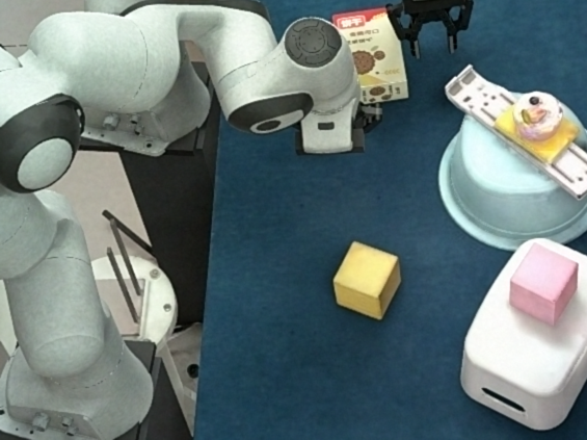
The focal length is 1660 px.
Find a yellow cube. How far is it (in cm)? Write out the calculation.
Pixel: (367, 284)
Edge pixels: (355, 310), (378, 249)
Size in the image = sqrt((378 - 355)^2 + (310 - 249)^2) = 65 px
Actual size ≈ 9.7 cm
Distance = focal length * actual size / size in the image = 1660 * 9.7 / 65 = 247.7 cm
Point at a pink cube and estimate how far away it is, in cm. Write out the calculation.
Pixel: (550, 275)
Edge pixels: (528, 313), (558, 253)
Size in the image = sqrt((558 - 528)^2 + (313 - 253)^2) = 67 px
Actual size ≈ 9.4 cm
Distance = focal length * actual size / size in the image = 1660 * 9.4 / 67 = 232.9 cm
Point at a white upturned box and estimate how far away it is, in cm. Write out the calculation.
Pixel: (542, 387)
Edge pixels: (496, 410), (581, 253)
Size in the image = sqrt((581 - 496)^2 + (410 - 253)^2) = 179 px
Actual size ≈ 24.7 cm
Distance = focal length * actual size / size in the image = 1660 * 24.7 / 179 = 229.1 cm
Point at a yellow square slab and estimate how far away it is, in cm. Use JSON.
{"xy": [560, 137], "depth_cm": 238.3}
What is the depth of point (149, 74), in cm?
187.8
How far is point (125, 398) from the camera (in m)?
2.271
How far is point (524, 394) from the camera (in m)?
2.217
